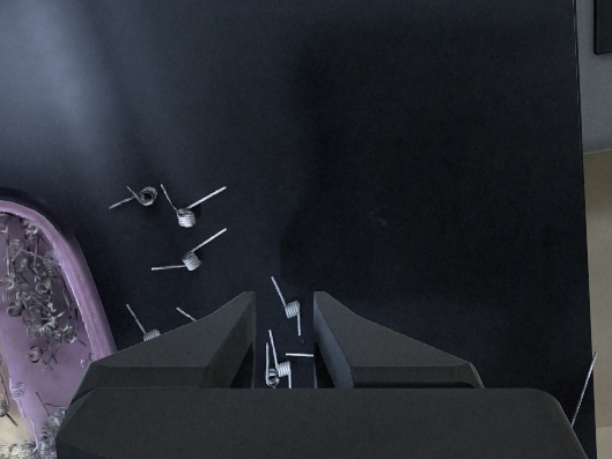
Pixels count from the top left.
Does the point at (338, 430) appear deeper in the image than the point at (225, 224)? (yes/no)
No

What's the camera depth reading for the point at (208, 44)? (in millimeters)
172 mm

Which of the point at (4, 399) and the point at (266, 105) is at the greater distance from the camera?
The point at (4, 399)

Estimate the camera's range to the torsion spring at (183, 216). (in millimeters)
187 mm

